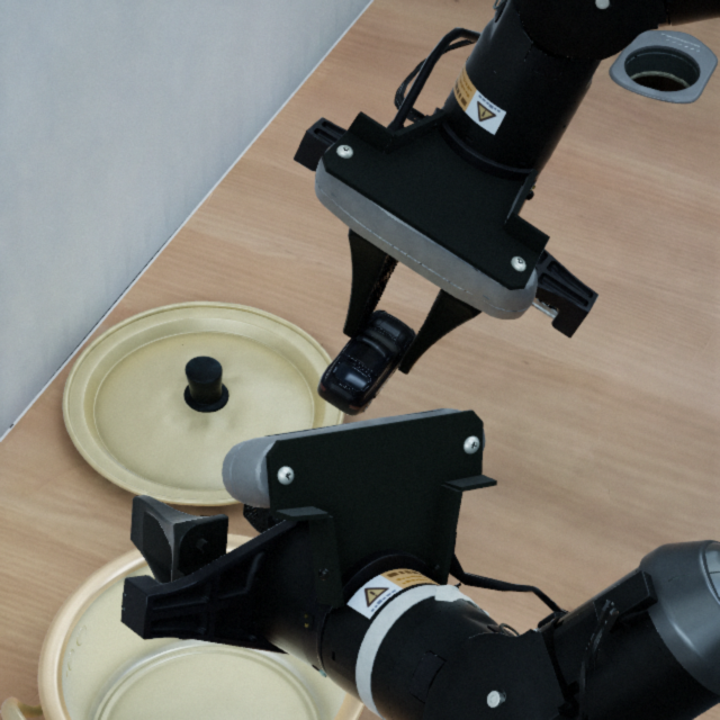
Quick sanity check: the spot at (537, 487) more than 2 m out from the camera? No
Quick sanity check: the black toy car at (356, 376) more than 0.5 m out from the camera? Yes
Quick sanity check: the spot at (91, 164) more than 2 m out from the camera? No
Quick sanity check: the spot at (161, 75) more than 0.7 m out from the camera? Yes
